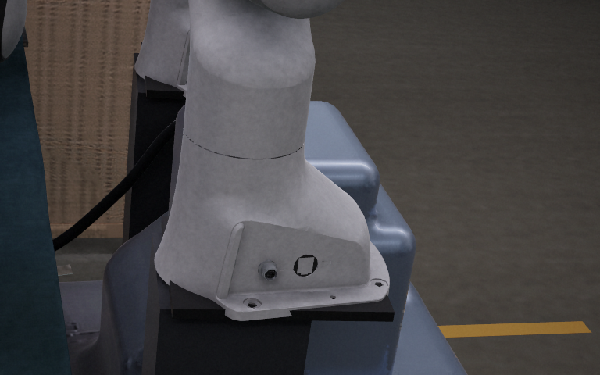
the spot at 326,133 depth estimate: 137.1 centimeters.
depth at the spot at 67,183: 249.3 centimeters.
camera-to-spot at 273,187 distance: 104.0 centimeters.
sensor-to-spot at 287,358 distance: 110.6 centimeters.
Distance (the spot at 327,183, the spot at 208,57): 18.0 centimeters.
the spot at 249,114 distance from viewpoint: 100.3 centimeters.
